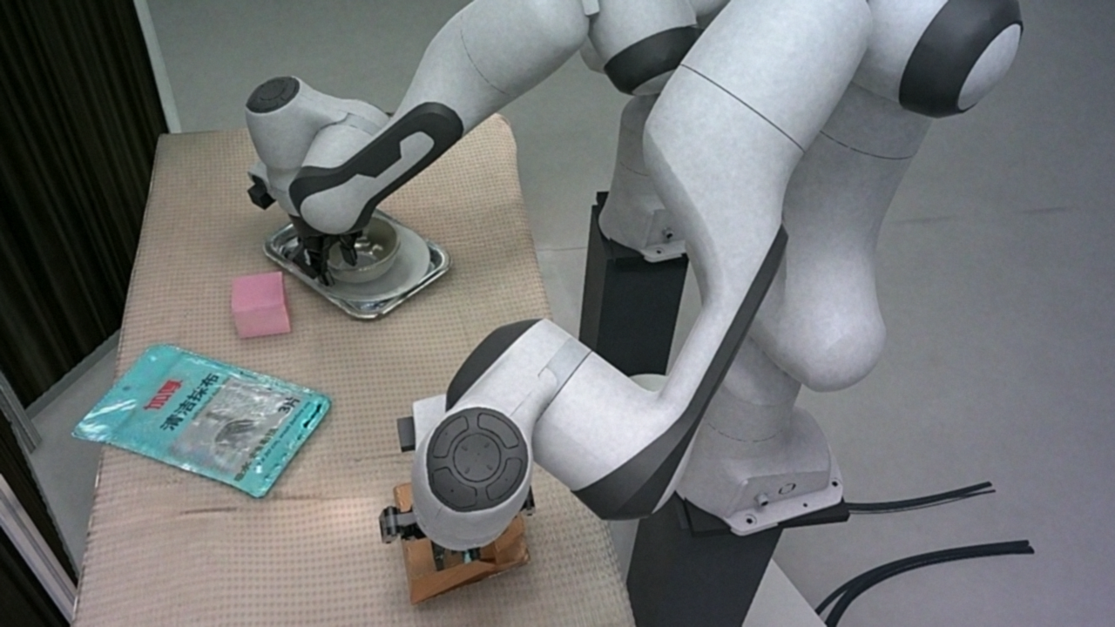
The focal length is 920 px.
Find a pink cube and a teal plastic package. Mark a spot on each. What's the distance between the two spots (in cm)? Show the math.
Pink cube: at (270, 308), depth ~ 129.7 cm
Teal plastic package: at (260, 419), depth ~ 119.4 cm
Difference in the image plane ~ 14.6 cm
Depth difference = 129.7 - 119.4 = 10.3 cm
Straight-line distance = sqrt(difference in the image plane**2 + depth difference**2) = sqrt(14.6**2 + 10.3**2) = 17.9 cm
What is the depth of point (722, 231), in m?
0.636
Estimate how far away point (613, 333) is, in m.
1.620
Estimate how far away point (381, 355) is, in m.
1.316
